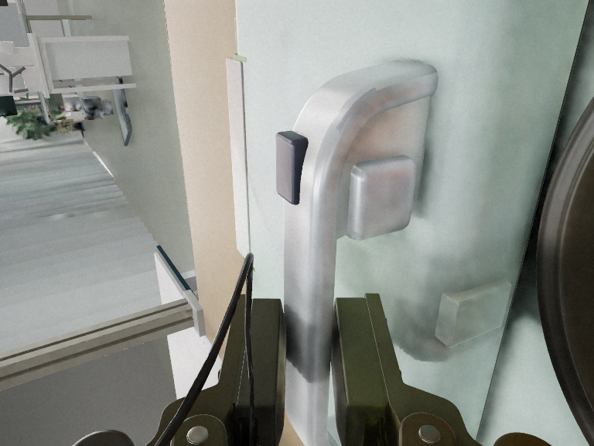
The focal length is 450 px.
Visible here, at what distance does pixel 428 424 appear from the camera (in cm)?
9.9

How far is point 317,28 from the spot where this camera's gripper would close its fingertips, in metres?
0.104

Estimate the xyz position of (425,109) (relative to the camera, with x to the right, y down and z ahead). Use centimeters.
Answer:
(3.4, -3.0, 11.9)

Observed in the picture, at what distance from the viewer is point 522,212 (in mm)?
131

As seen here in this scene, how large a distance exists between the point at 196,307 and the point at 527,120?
727 mm

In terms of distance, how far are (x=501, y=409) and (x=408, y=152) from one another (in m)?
0.117

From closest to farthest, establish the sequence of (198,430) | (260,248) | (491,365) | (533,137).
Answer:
1. (198,430)
2. (533,137)
3. (491,365)
4. (260,248)

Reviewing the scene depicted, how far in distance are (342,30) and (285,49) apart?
0.141 ft

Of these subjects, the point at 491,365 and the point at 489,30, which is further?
the point at 491,365

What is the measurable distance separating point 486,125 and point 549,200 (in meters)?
0.029

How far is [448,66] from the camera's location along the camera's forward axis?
4.40 inches

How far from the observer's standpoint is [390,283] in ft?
0.500

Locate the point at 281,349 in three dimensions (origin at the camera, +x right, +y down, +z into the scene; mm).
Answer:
(-5, 37, 130)

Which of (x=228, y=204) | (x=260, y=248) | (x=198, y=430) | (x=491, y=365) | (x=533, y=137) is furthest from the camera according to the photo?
(x=228, y=204)

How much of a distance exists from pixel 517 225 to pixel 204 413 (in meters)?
0.101

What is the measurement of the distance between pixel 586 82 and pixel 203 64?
464mm

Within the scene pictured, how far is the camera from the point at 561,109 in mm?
122

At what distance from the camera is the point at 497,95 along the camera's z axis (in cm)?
10.9

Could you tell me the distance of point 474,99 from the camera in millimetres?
110

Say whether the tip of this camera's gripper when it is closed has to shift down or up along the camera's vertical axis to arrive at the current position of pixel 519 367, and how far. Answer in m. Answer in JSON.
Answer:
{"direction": "down", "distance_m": 0.019}

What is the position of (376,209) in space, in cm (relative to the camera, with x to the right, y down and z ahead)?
(2.1, -0.4, 11.8)

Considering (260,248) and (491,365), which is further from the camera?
(260,248)

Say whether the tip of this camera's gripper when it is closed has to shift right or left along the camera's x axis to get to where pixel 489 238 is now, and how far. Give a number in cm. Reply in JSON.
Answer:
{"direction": "right", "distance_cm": 5.2}

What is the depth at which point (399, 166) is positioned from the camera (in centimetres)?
11.7

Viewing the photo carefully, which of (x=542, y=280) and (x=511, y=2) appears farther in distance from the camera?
(x=542, y=280)

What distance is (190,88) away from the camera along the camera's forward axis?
1.910 ft

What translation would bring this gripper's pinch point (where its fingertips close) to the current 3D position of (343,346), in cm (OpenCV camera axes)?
(1.0, 0.2, -2.7)
